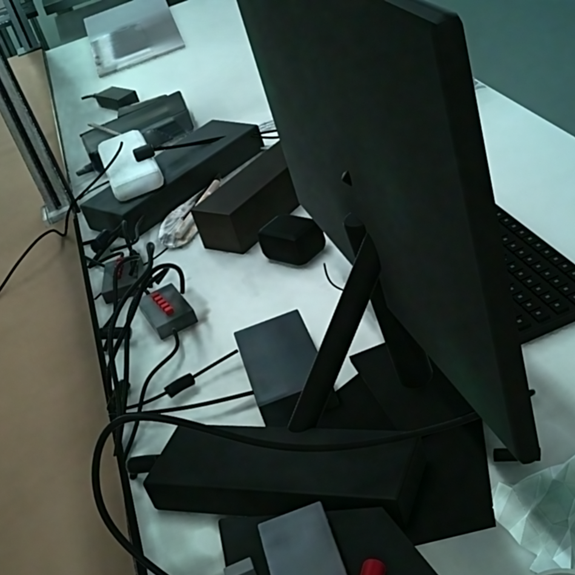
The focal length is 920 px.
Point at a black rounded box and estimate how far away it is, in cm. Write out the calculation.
Location: (292, 248)
Endpoints: (257, 233), (325, 245)
Span in the image = sqrt((325 - 257)^2 + (245 - 233)^2) = 69 px
Real span: about 9.1 cm
Depth = focal length * real span / span in the image = 920 * 9.1 / 69 = 121.3 cm
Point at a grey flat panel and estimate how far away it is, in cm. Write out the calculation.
Location: (122, 26)
Endpoints: (91, 48), (173, 18)
Span in the image = sqrt((173 - 91)^2 + (48 - 18)^2) = 87 px
Real span: about 22.8 cm
Depth = focal length * real span / span in the image = 920 * 22.8 / 87 = 241.1 cm
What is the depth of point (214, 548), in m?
0.837
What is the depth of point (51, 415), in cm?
106.5
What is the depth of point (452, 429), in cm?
87.8
